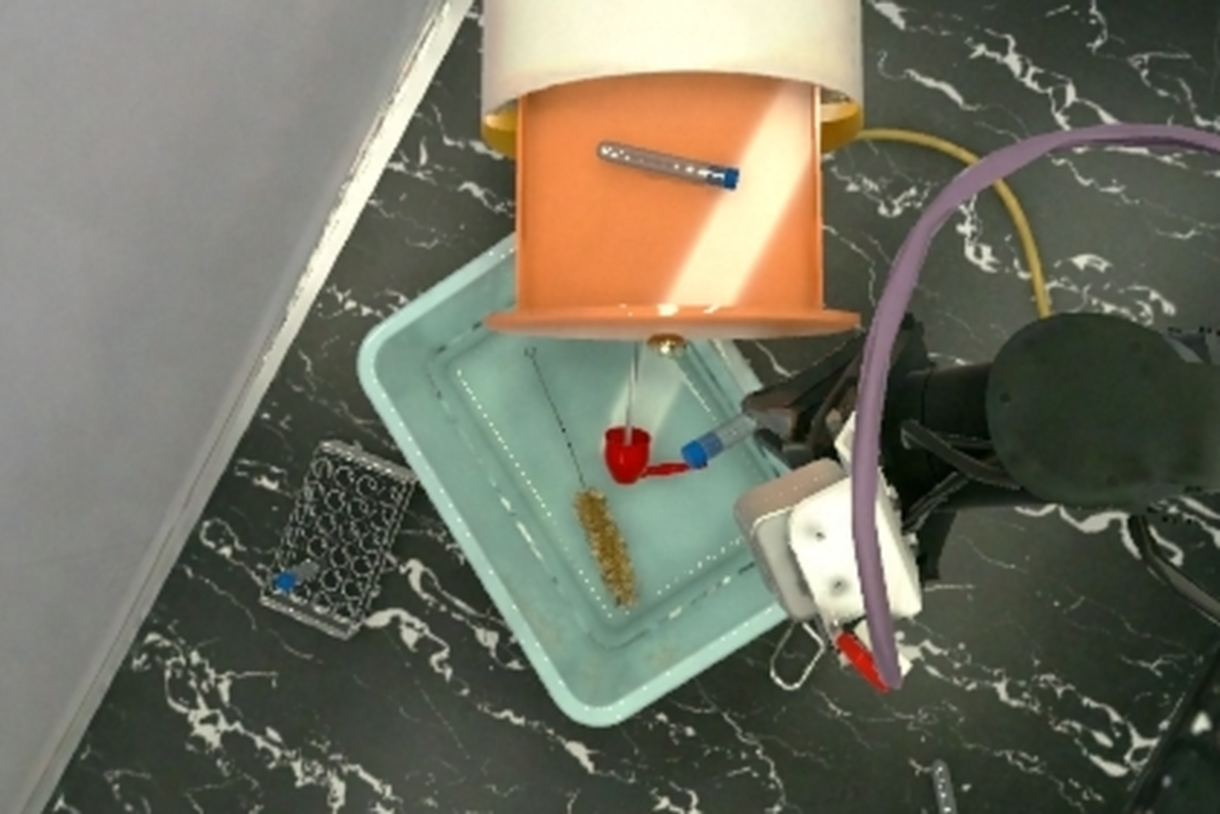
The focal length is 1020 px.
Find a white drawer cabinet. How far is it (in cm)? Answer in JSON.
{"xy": [650, 27], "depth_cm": 54.6}
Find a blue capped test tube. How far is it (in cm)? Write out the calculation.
Pixel: (685, 169)
Edge pixels: (597, 148), (724, 177)
Size in the image = sqrt((724 - 597)**2 + (177 - 148)**2) = 130 px
Real size ~ 7.6 cm
Distance = focal length * real size / size in the image = 1020 * 7.6 / 130 = 59.6 cm
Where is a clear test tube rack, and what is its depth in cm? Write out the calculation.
Pixel: (375, 496)
Edge pixels: (306, 622), (370, 454)
Size in the image = sqrt((370 - 306)**2 + (622 - 454)**2) = 180 px
Real size ~ 13.4 cm
Distance = focal length * real size / size in the image = 1020 * 13.4 / 180 = 75.9 cm
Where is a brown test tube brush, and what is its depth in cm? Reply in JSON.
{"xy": [610, 560], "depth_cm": 75.6}
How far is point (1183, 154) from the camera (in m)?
0.742
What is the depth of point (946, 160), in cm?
76.6
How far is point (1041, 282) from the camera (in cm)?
74.2
